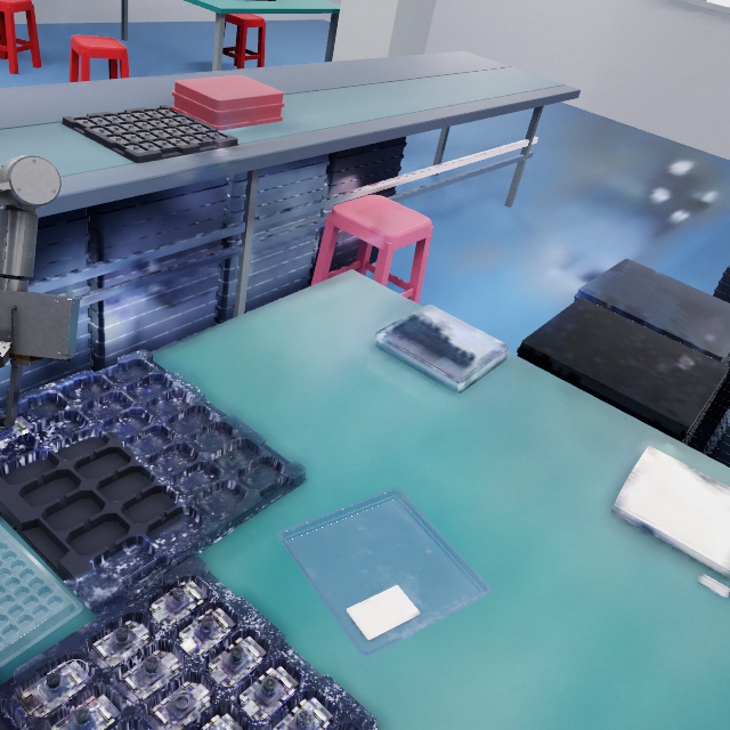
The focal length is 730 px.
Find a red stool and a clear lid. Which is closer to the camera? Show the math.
Red stool: at (356, 219), depth ≈ 282.2 cm
Clear lid: at (370, 561), depth ≈ 100.8 cm
Depths: 100.8 < 282.2
Closer to the camera: clear lid
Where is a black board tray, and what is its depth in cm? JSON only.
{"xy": [330, 699], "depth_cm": 81.2}
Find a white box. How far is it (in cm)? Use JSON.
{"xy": [690, 500], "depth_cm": 123.2}
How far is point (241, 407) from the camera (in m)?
1.237
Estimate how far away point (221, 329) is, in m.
1.426
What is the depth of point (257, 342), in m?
1.409
